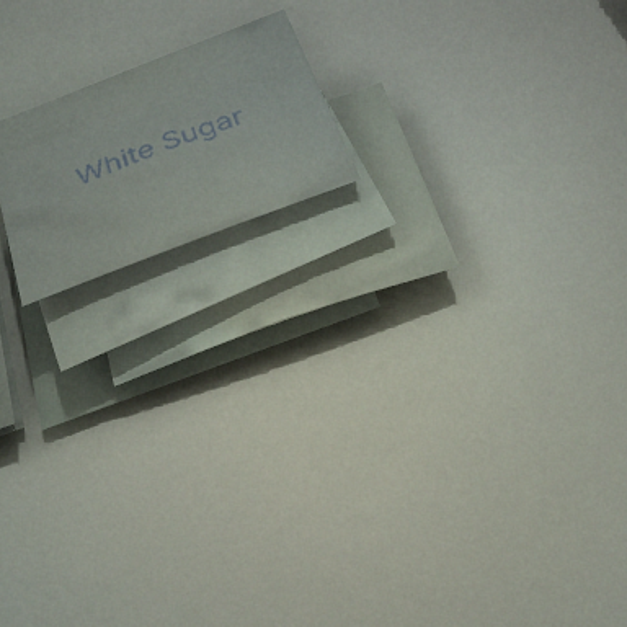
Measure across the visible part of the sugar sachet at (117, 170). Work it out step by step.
Actual size: about 6.3 cm
Endpoints: (3, 213), (321, 94)
Size in the image = sqrt((321 - 3)^2 + (213 - 94)^2) = 340 px
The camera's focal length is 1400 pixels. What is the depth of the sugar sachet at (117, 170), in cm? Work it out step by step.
Depth = focal length * actual size / size in the image = 1400 * 6.3 / 340 = 25.9 cm
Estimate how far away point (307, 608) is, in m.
0.221
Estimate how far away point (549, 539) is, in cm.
22.0
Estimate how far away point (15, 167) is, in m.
0.268
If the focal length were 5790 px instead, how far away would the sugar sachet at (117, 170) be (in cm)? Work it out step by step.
Depth = focal length * actual size / size in the image = 5790 * 6.3 / 340 = 107.3 cm
